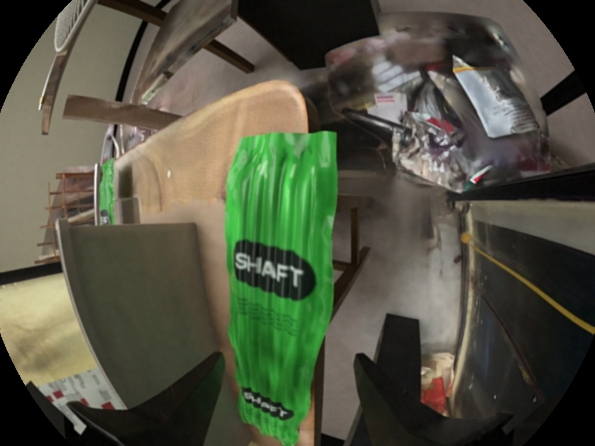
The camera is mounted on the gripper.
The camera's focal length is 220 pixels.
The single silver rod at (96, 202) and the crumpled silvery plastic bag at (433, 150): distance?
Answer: ~738 mm
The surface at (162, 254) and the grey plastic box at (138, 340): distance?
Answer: ~52 mm
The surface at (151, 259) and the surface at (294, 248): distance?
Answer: ~80 mm
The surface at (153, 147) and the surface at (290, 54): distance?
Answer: ~804 mm
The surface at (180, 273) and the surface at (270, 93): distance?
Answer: ~117 mm
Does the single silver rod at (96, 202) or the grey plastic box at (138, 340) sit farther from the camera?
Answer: I think the single silver rod.
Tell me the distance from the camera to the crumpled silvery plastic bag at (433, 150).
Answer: The depth is 512 mm.
